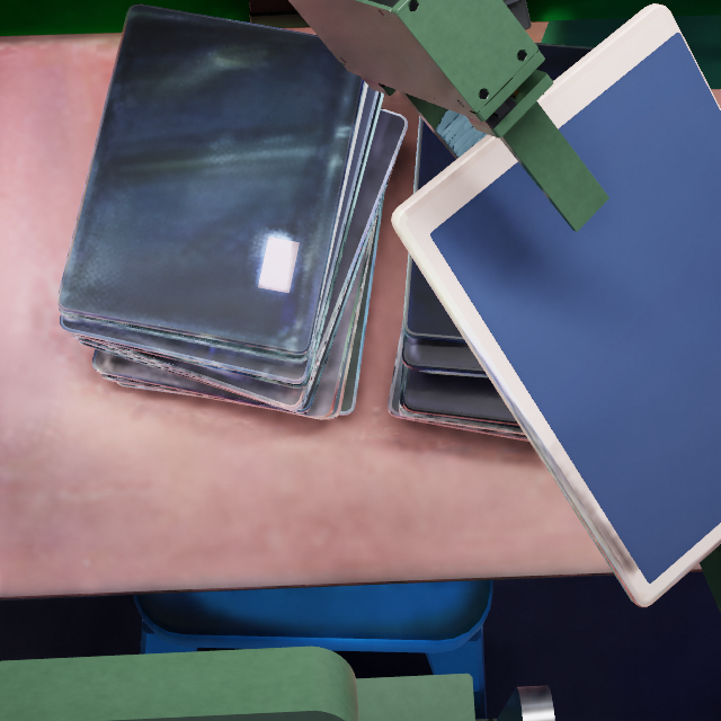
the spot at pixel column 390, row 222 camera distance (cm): 153
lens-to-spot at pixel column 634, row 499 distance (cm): 114
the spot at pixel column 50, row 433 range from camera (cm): 148
